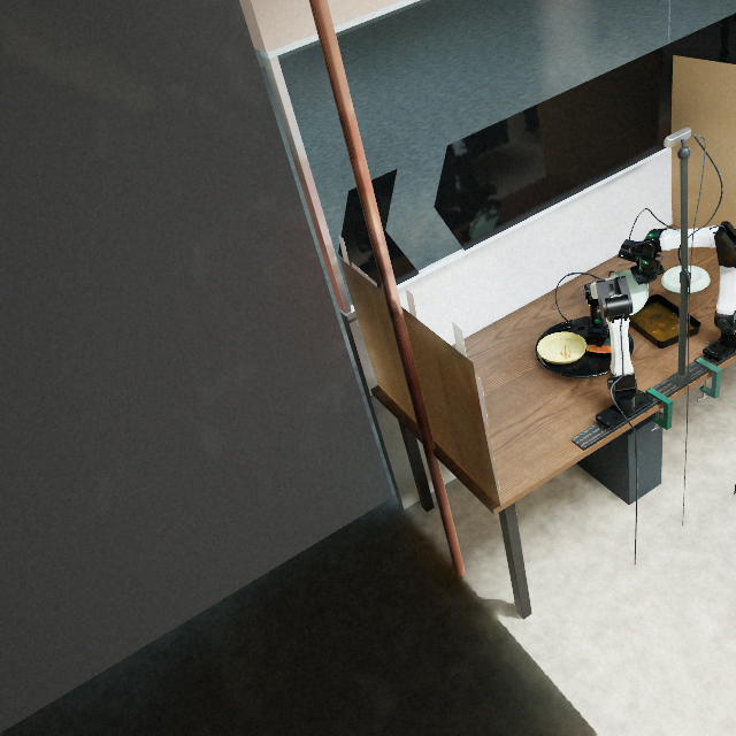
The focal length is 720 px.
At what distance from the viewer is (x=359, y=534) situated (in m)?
3.29

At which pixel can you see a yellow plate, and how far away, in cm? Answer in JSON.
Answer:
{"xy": [566, 352], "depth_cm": 278.6}

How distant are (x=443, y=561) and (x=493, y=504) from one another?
862 millimetres

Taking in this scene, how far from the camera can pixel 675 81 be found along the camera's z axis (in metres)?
2.91

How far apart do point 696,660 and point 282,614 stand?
1.60 metres

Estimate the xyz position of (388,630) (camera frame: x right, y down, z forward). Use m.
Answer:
(0.080, 1.047, 2.875)

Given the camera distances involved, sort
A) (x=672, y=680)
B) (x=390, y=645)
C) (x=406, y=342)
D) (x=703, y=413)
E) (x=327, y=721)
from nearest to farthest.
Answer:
(x=406, y=342) < (x=672, y=680) < (x=327, y=721) < (x=390, y=645) < (x=703, y=413)

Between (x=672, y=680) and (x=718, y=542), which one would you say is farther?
(x=718, y=542)

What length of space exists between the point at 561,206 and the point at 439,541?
1508mm

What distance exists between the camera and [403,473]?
3220 millimetres

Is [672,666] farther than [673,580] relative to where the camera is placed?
No

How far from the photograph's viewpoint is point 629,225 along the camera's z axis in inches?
125.62

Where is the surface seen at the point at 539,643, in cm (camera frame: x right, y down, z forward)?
(64.1, 102.7, 269.1)

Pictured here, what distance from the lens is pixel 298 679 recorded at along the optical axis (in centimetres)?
280.1

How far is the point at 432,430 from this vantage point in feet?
8.30

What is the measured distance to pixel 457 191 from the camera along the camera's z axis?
2.70m

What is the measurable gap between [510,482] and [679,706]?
0.95 metres

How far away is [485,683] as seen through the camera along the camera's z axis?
2619mm
